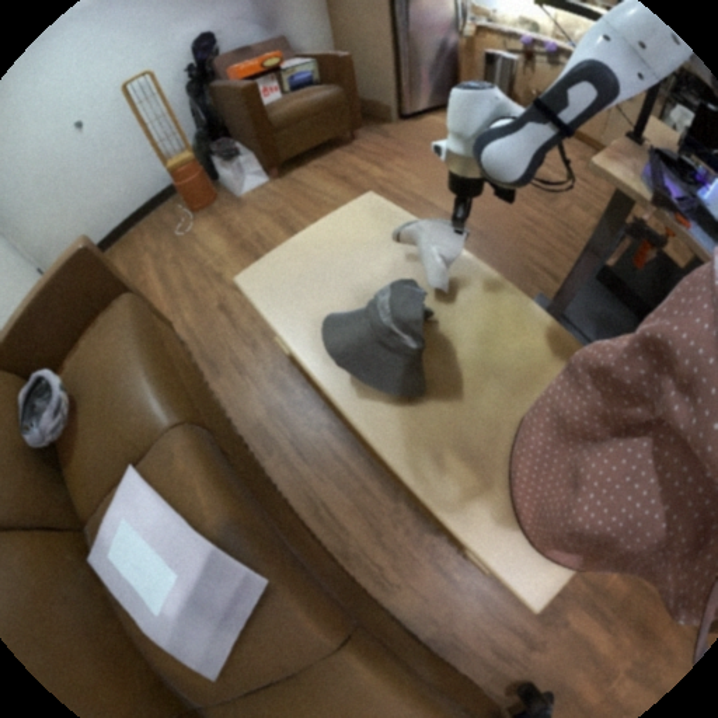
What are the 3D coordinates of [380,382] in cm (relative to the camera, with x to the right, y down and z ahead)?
(3.9, 4.2, 56.4)

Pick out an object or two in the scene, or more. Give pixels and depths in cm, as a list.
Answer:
- white bag (244, 170): 161.2 cm
- golf bag (198, 110): 140.2 cm
- grey hat (396, 363): 53.9 cm
- white mailer (195, 584): 43.3 cm
- floor-standing appliance (194, 185): 154.8 cm

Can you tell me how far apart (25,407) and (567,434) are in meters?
1.361

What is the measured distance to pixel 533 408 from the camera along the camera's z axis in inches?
17.49

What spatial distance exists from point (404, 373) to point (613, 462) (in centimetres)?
36.9

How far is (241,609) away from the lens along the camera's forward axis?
413 mm

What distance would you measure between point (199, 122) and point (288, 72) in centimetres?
66.5

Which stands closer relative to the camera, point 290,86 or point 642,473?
point 642,473

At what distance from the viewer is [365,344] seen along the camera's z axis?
0.523m

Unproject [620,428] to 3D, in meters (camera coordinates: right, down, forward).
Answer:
(0.333, 0.089, 0.295)

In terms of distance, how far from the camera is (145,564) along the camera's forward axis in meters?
0.462

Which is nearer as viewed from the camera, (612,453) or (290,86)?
(612,453)

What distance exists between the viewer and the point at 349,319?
0.541 metres

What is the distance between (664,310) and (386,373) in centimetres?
43.9

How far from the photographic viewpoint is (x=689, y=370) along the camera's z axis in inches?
5.52

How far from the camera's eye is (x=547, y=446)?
1.377 feet

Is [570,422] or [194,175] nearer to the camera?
[570,422]

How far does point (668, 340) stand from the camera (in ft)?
0.552
